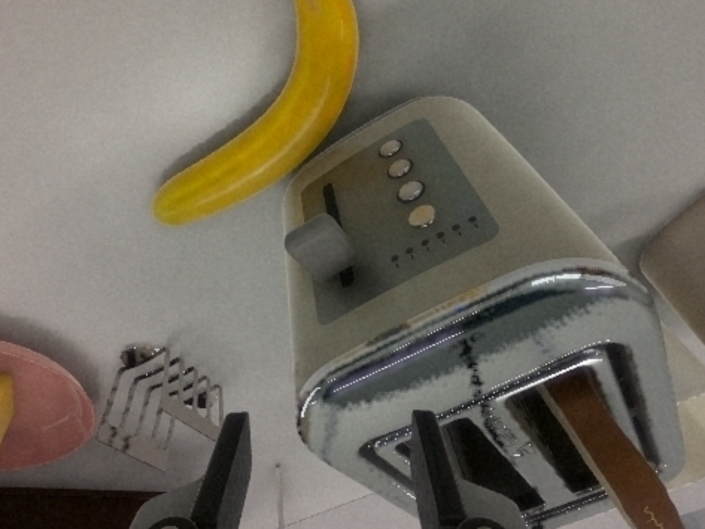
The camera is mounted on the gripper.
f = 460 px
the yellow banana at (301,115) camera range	25.1 cm
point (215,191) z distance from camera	27.5 cm
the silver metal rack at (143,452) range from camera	41.4 cm
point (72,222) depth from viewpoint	31.2 cm
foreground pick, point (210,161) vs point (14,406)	Point (210,161)
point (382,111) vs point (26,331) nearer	Point (382,111)
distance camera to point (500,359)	17.3 cm
